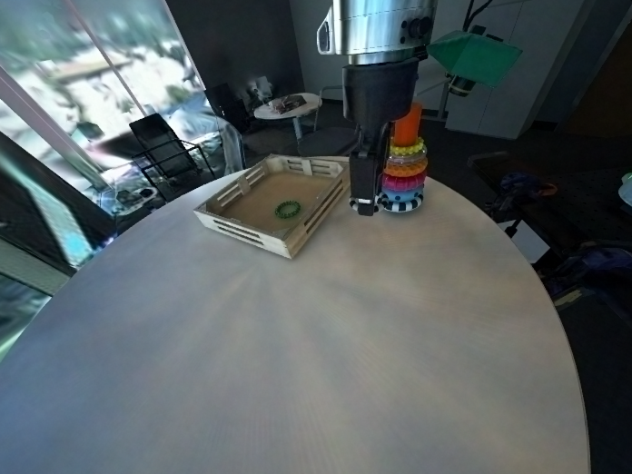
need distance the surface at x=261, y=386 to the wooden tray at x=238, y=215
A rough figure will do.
0.39 metres
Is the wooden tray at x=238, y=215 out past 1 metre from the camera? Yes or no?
no
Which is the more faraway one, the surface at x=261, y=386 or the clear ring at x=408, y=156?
the clear ring at x=408, y=156
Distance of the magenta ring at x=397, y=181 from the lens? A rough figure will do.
0.40 metres
